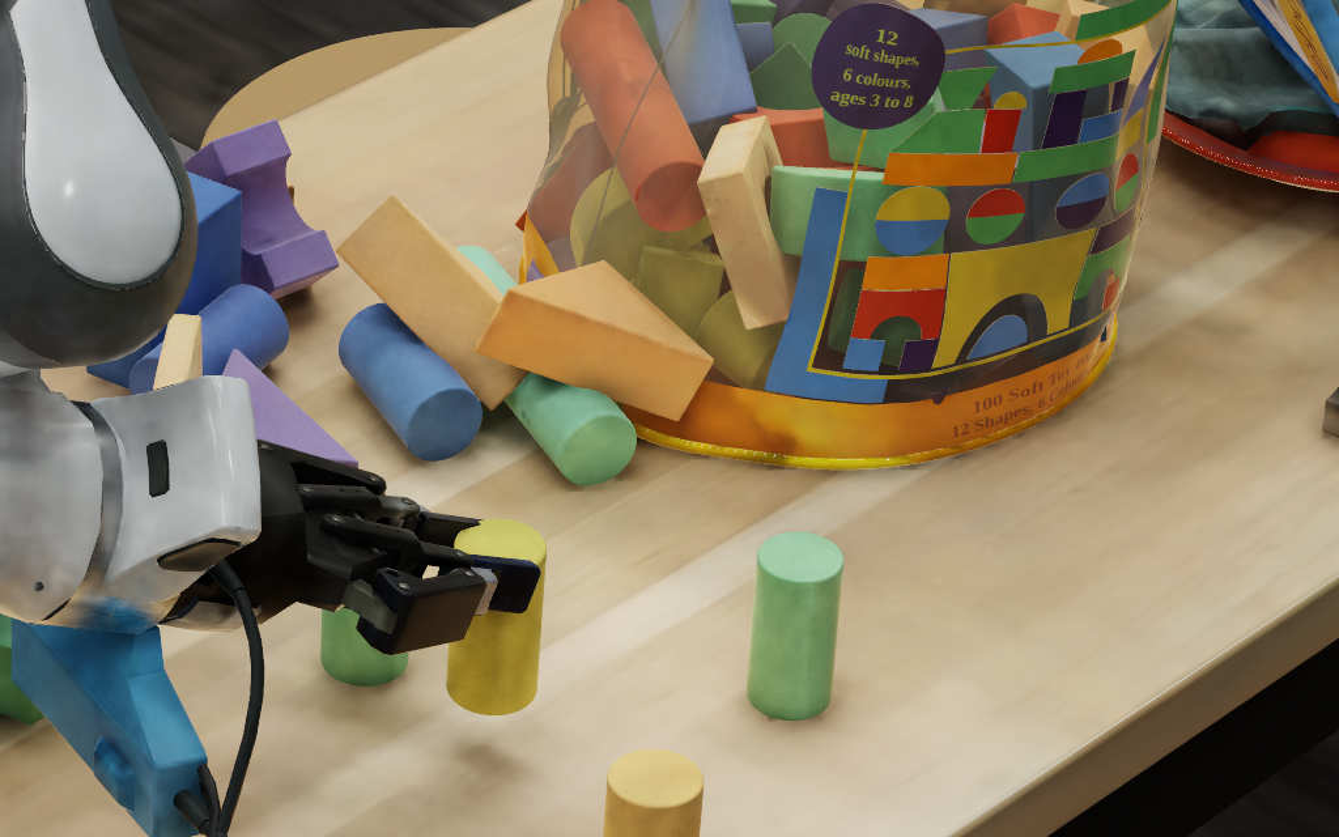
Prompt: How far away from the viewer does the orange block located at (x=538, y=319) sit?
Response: It's about 2.28 metres away.

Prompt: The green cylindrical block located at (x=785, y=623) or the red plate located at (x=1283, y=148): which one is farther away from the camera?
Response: That's the red plate.

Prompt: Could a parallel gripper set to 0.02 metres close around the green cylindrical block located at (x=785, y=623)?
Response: No

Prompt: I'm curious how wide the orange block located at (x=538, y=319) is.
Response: Maybe 0.06 metres.

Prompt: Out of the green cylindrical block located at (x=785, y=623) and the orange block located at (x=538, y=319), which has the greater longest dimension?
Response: The orange block is the bigger object.

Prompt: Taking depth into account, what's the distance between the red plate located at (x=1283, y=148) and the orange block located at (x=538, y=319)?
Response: Around 0.48 metres.

